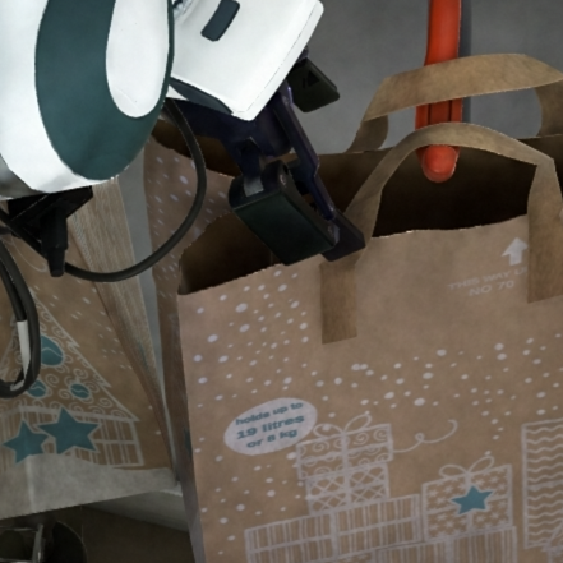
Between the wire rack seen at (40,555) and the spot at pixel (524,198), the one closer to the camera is the spot at pixel (524,198).
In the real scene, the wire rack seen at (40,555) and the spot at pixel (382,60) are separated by 0.69 m, point to point.
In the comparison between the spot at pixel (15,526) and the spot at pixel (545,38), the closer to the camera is the spot at pixel (545,38).
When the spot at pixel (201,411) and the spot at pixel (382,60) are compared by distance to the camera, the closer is the spot at pixel (201,411).
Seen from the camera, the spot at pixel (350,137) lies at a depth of 2.46 m.
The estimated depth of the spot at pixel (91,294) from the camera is 1.81 m.
